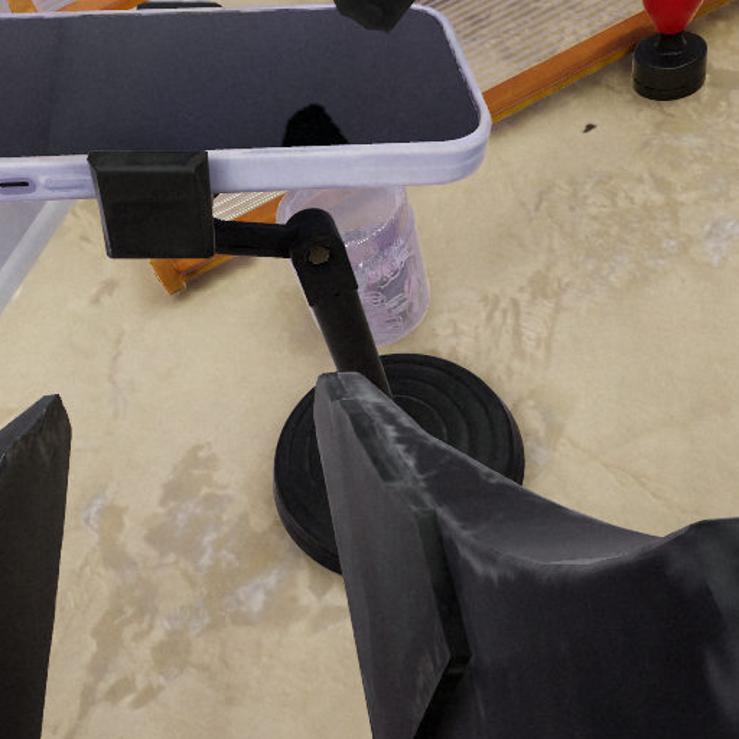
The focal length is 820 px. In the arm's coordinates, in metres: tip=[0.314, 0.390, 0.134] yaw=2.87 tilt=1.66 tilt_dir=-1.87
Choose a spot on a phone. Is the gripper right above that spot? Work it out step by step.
Phone: pixel (354, 95)
Going straight down, the gripper lands at: (413, 725)
Offset right in the image ≈ 0.038 m (as if seen from straight overhead; perspective puts the point's pixel left of the landing spot)
Offset up in the image ≈ 0.083 m
Image right, in the arm's axes = (cos(yaw), sin(yaw)) = (cos(2.87), sin(2.87)) = (-0.963, 0.268)
Image up, in the arm's axes = (-sin(yaw), cos(yaw)) = (-0.268, -0.963)
Move = offset right × image right + offset up × image up = 0.038 × (-0.963, 0.268) + 0.083 × (-0.268, -0.963) = (-0.059, -0.070) m
Goal = tip + move = (0.314, 0.390) + (-0.059, -0.070) = (0.255, 0.320) m
Distance to move = √((-0.059)² + (-0.070)²) = 0.092 m
Lined up (within 0.02 m)? 0.092 ≥ 0.02, so no
